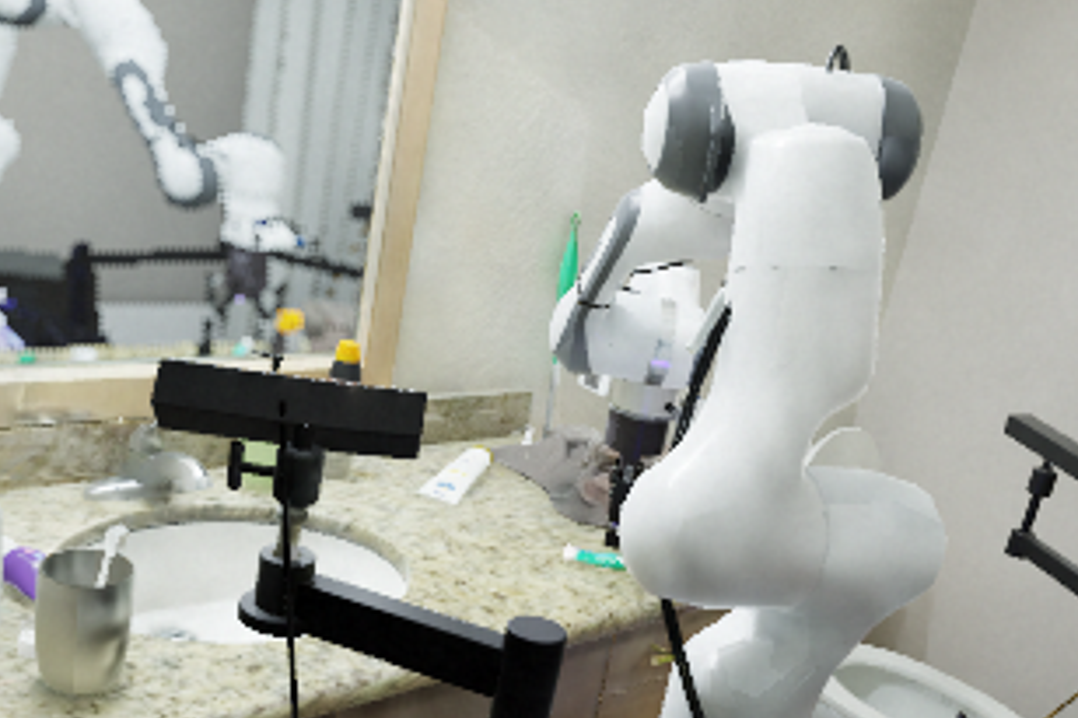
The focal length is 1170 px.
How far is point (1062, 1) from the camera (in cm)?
234.0
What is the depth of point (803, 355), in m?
0.812
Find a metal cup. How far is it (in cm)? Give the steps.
Position in the image: (71, 618)
Endpoints: (85, 546), (85, 692)
Apparent size = 692 - 546 = 146 px
Physical size ≈ 13.1 cm
Distance from the camera = focal length · physical size / apparent size = 1170 · 13.1 / 146 = 105.0 cm
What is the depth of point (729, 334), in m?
0.851
